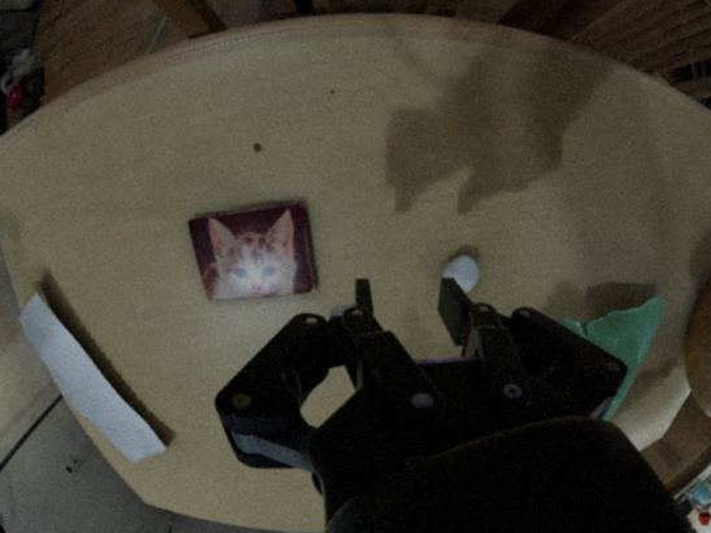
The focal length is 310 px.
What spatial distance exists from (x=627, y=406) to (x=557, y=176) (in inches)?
18.02

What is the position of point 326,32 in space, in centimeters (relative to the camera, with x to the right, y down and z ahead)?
(-2.3, -17.6, 18.5)

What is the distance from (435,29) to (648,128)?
25.9cm

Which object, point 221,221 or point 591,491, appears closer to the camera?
point 591,491

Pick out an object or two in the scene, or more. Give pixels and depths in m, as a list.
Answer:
- white paper sheet (54,343): 0.276 m
- cat picture block (259,253): 0.236 m

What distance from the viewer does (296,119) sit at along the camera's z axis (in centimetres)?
20.9

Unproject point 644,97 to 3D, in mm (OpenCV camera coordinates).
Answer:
(309, -180, 190)

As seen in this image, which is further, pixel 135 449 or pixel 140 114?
pixel 135 449

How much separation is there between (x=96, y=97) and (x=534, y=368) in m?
0.390

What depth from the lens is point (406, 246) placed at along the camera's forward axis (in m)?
0.245

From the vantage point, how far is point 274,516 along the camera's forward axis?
40.9 centimetres

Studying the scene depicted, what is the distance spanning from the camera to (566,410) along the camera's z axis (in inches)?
2.69

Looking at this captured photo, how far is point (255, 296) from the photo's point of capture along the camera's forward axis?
9.86 inches

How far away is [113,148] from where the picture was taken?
20.7cm

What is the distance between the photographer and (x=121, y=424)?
0.321 metres

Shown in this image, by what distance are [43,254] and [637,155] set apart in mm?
680

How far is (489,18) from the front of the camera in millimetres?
760

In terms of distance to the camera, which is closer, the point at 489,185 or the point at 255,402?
the point at 255,402
